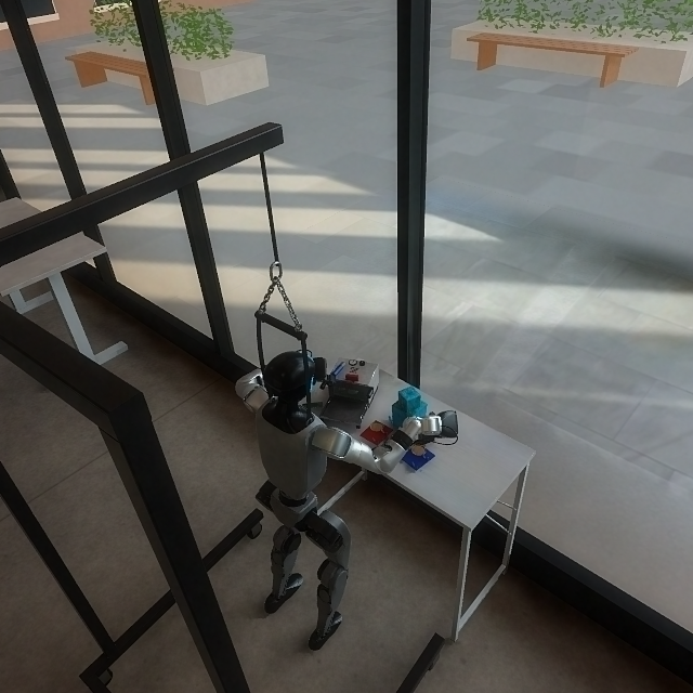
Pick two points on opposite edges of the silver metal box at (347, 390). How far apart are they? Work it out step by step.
True span ≈ 24.9 cm
Opposite edges: (341, 422), (354, 359)
Span in pixels = √((354 − 341)² + (422 − 359)²) = 64 px
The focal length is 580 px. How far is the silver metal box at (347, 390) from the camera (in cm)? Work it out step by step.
Distance = focal length × true span ÷ span in pixels = 580 × 24.9 ÷ 64 = 225.7 cm
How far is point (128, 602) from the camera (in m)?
2.402
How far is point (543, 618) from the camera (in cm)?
225.7
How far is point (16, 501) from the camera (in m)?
1.567
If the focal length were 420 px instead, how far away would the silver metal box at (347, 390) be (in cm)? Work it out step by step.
Distance = focal length × true span ÷ span in pixels = 420 × 24.9 ÷ 64 = 163.4 cm
